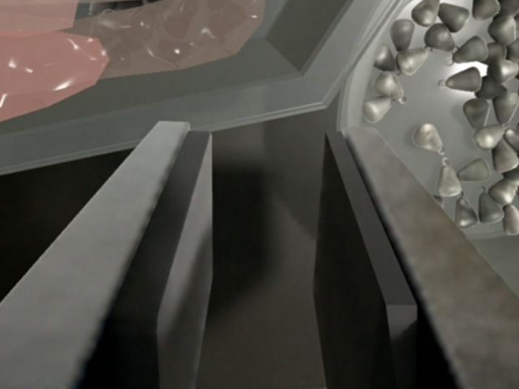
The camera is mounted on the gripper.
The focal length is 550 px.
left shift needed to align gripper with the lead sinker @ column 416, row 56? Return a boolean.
false
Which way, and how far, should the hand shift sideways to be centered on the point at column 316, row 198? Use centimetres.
Around 2 centimetres to the right.
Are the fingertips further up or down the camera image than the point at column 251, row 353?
The fingertips are further up in the camera image.
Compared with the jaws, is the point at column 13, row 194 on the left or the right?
Easy: left.
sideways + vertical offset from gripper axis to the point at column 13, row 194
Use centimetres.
The gripper should go 10 centimetres to the left and 5 centimetres down.
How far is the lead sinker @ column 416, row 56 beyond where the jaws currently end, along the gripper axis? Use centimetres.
13 centimetres or so.
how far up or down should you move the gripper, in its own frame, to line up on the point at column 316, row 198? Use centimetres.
Move the gripper 5 centimetres down.
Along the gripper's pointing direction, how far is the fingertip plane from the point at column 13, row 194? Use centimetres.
About 13 centimetres along the axis.
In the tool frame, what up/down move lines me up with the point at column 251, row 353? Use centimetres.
The gripper's vertical error to the point at column 251, row 353, expressed in its own frame, is 12 centimetres down.
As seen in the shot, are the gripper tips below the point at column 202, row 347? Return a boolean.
False.
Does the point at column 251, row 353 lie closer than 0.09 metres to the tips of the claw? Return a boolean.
false
